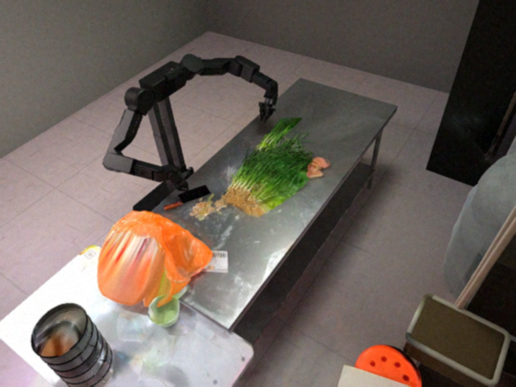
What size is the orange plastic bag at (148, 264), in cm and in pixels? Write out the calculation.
Actual span: about 46.4 cm
Endpoints: (126, 304), (173, 222)
Span in pixels = sqrt((173 - 126)^2 + (304 - 222)^2) = 95 px
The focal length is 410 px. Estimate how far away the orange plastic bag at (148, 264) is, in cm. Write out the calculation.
Depth = focal length * actual span / span in pixels = 410 * 46.4 / 95 = 200.3 cm
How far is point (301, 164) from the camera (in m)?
2.459
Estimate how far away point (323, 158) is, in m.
2.536
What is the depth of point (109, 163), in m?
2.167
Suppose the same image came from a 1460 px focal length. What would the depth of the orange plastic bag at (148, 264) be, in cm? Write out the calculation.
Depth = focal length * actual span / span in pixels = 1460 * 46.4 / 95 = 713.1 cm
